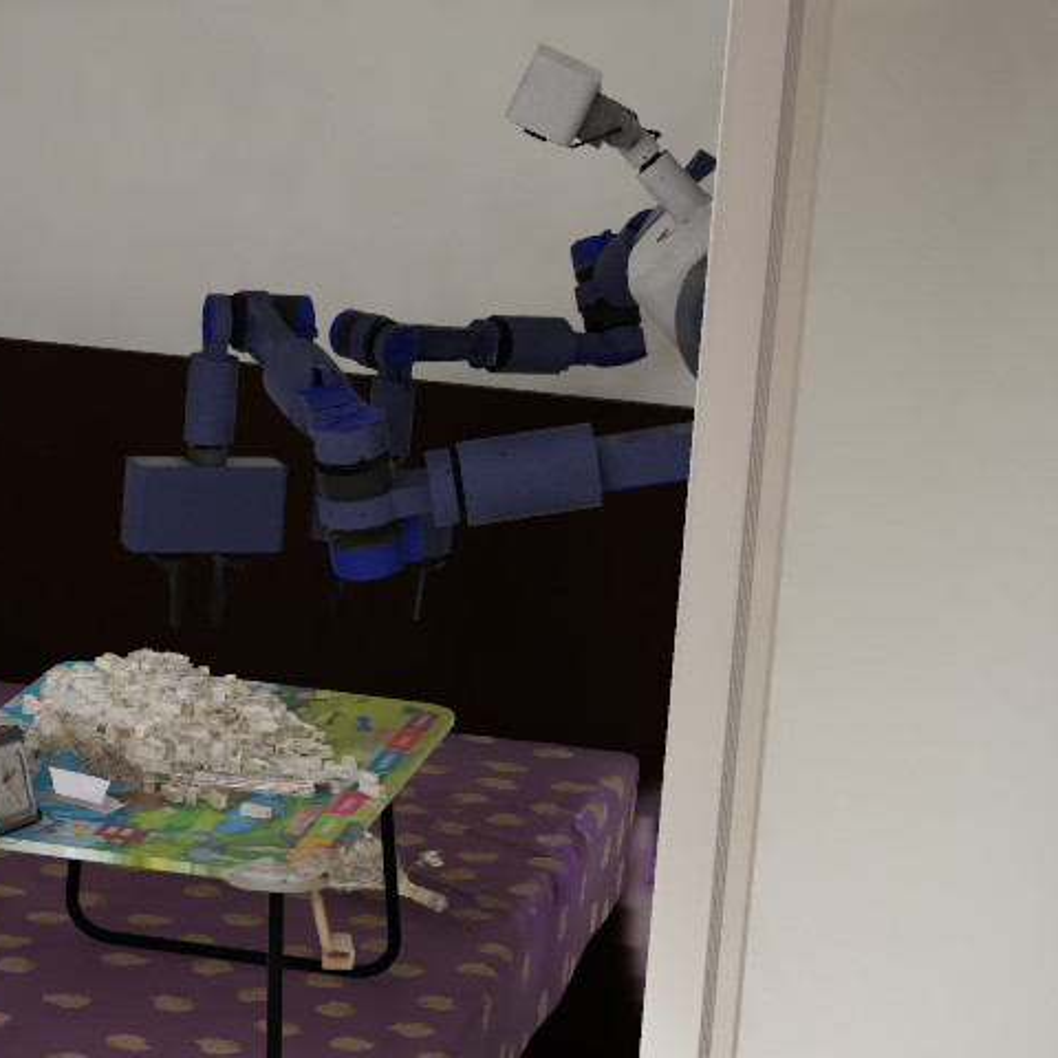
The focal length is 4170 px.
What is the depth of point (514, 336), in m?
4.598
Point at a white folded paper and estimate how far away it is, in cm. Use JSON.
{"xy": [80, 783], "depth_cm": 371.9}
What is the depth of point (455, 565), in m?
5.109
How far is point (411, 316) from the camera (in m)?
5.076
